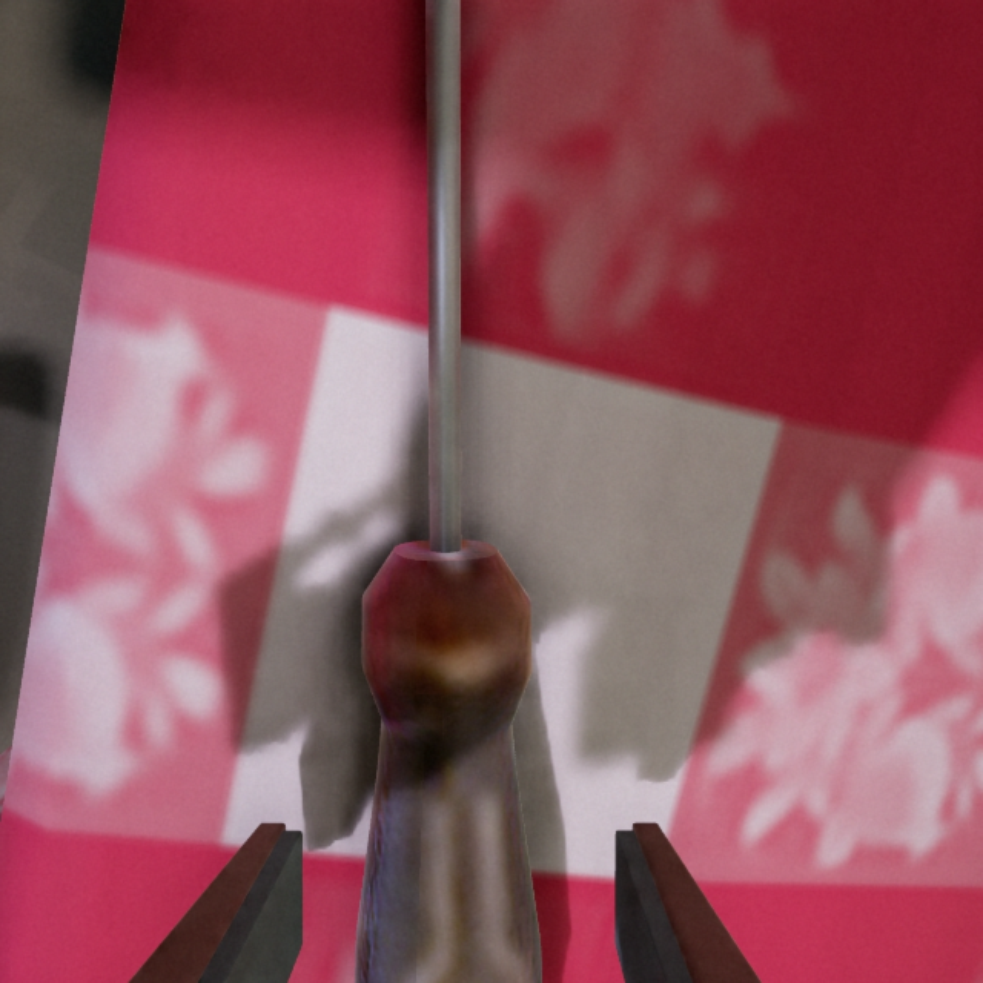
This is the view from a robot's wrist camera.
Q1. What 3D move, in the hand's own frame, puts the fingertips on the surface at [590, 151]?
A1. Right 2.3 cm, then up 12.4 cm, then forward 0.8 cm

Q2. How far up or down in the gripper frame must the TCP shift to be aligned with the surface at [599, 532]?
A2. Up 5.7 cm

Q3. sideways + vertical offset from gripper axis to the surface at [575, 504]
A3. Right 2.1 cm, then up 6.2 cm

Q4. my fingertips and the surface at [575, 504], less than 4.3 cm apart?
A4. No

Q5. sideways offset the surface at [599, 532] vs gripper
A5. Right 2.6 cm

